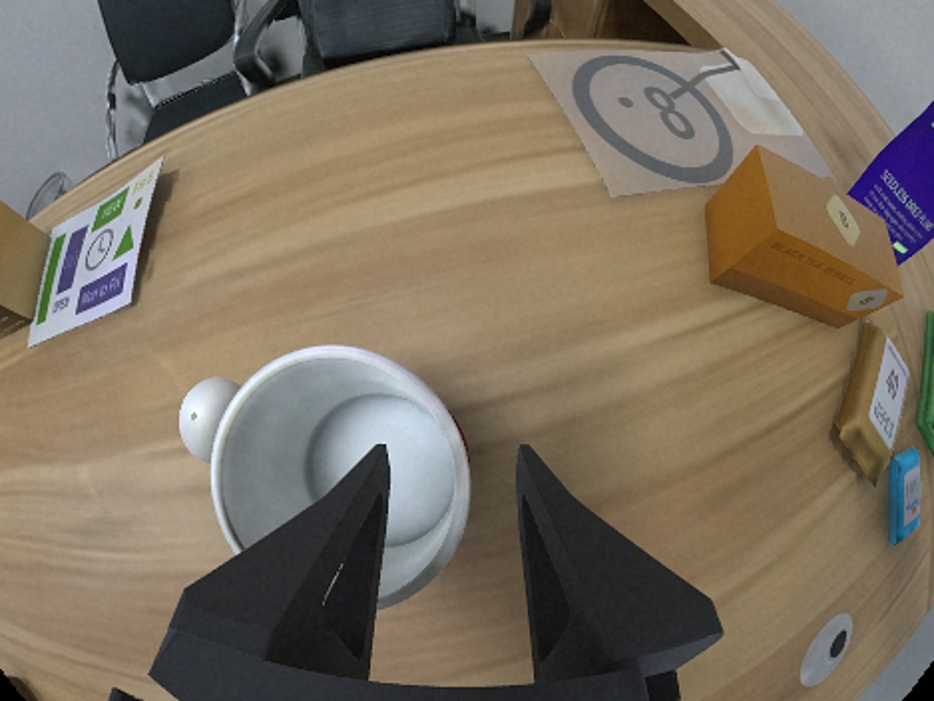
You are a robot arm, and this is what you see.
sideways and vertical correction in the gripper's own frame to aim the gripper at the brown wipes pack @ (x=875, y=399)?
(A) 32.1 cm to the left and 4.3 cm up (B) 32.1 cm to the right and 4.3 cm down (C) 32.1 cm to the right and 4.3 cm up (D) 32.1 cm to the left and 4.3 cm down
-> B
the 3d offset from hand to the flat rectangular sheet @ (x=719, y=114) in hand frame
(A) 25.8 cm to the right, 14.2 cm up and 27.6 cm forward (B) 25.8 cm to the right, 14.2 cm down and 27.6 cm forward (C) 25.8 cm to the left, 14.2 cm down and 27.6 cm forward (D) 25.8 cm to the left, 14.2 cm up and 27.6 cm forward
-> A
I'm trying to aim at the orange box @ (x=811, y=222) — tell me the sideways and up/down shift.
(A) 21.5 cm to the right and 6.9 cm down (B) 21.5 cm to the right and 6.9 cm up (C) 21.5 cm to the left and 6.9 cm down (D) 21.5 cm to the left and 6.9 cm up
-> B
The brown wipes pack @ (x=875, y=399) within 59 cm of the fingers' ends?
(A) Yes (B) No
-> A
